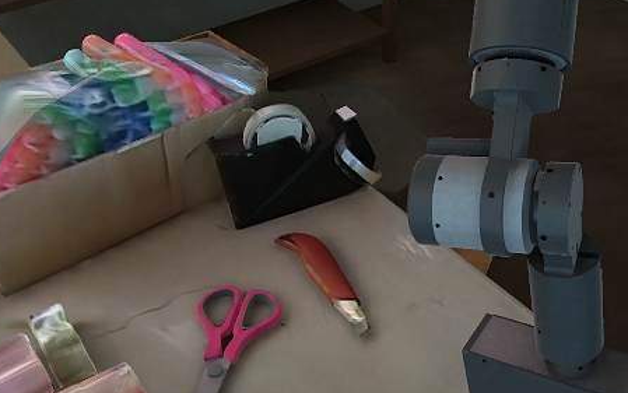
1. What's the 3D distance the cardboard box near 32,220 to the black tape dispenser near 322,175? Roughly is fine.
Around 33 centimeters.
2. Work out how far the cardboard box near 32,220 is from the camera's viewpoint. Roughly is fine.
Around 90 centimeters.
3. What's the 3D distance the point at 73,358 to the point at 231,59? Roughly is fine.
Around 40 centimeters.
